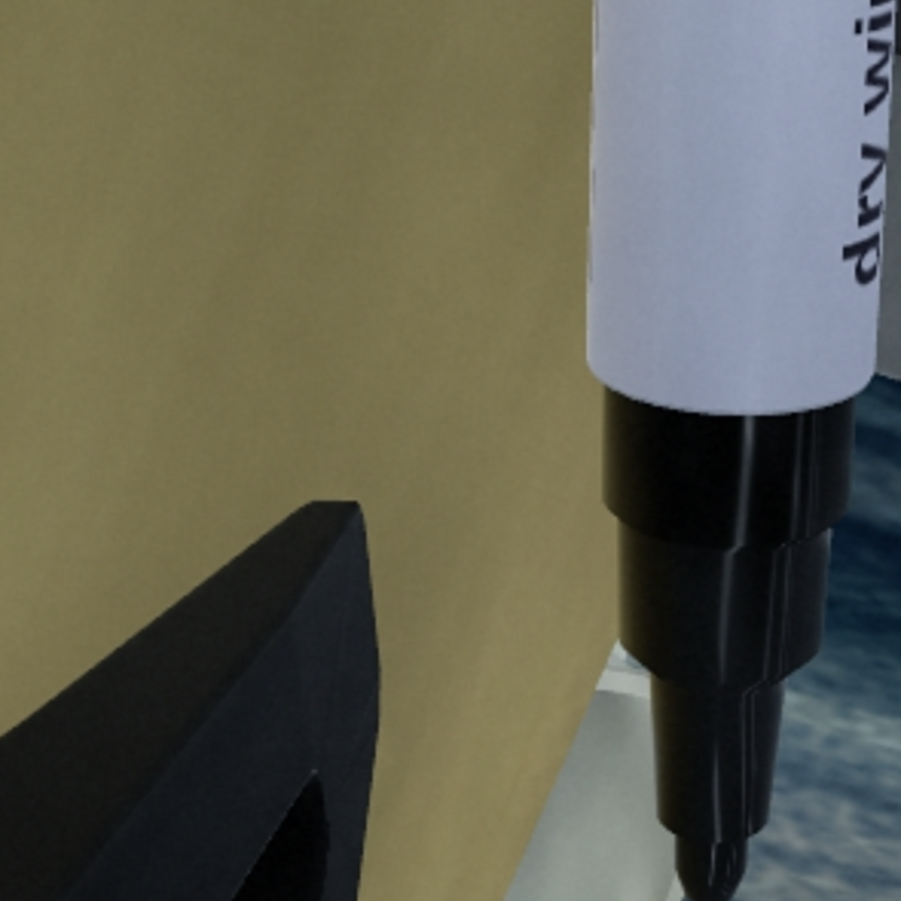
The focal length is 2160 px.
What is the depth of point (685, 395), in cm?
11.8
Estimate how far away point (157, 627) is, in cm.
9.4
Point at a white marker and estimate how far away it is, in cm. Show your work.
Location: (694, 145)
Endpoints: (589, 168), (885, 175)
Span in pixels = sqrt((885 - 589)**2 + (175 - 168)**2) = 296 px
True span ~ 1.6 cm
Depth = focal length * true span / span in pixels = 2160 * 1.6 / 296 = 11.7 cm
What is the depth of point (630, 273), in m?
0.118
